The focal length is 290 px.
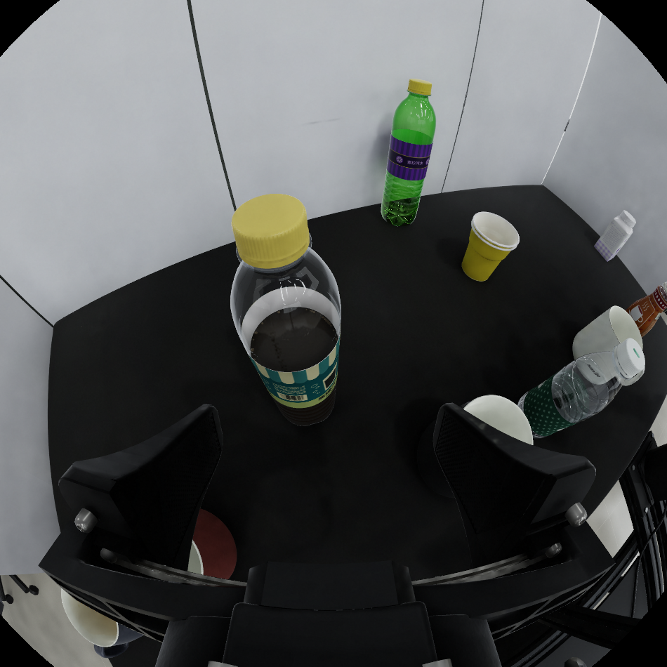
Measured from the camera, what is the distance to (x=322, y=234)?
0.452 meters

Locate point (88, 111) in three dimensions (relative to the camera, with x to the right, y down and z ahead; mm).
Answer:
(-270, -251, 176)

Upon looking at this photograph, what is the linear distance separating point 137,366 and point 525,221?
752mm

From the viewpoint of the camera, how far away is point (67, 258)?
30.1 cm

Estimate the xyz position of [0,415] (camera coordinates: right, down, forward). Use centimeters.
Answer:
(-44.4, 10.9, 19.6)

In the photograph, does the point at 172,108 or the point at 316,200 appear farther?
the point at 316,200

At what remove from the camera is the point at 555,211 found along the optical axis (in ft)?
1.792

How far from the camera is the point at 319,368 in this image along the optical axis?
172 mm

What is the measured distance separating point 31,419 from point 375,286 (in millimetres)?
562

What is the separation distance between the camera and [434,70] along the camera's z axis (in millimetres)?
297

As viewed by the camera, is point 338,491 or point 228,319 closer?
point 338,491

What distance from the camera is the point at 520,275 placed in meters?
0.422

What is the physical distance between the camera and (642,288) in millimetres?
438

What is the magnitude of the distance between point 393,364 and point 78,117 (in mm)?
481

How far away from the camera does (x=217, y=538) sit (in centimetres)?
19.4

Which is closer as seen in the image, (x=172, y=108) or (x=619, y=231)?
(x=172, y=108)

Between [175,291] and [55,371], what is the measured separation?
0.254m
